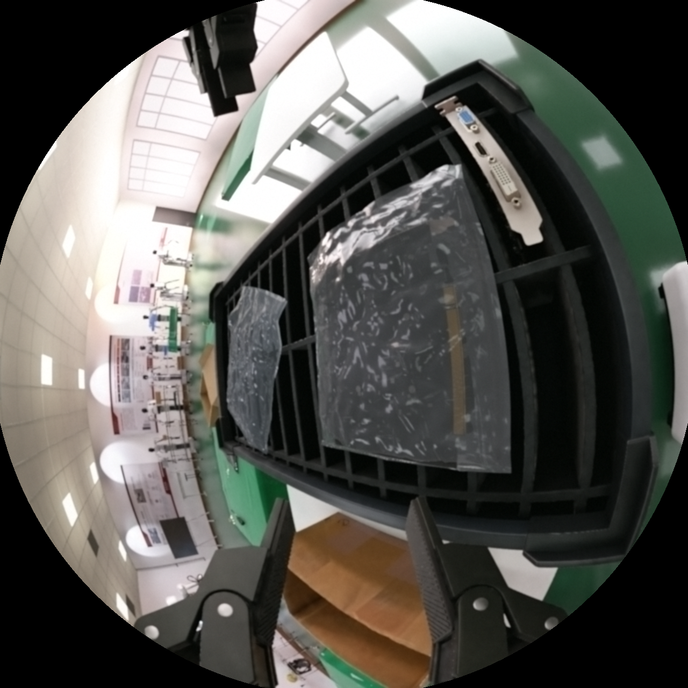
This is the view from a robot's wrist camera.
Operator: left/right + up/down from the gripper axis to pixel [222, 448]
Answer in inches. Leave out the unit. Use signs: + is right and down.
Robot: [-9.5, 7.4]
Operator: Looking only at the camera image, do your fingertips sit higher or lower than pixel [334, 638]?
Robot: higher
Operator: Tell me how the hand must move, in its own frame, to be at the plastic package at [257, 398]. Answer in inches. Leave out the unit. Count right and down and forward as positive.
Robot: [-4.4, 1.5, 8.2]
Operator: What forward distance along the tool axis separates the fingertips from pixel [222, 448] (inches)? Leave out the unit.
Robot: 11.8
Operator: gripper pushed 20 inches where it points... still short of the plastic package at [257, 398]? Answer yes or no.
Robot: no
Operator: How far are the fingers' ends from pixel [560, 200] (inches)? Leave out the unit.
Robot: 8.9
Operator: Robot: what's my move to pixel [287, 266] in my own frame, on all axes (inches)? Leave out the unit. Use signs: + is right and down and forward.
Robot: [-2.9, -5.0, 9.4]
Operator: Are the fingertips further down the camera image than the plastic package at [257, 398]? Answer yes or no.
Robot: yes
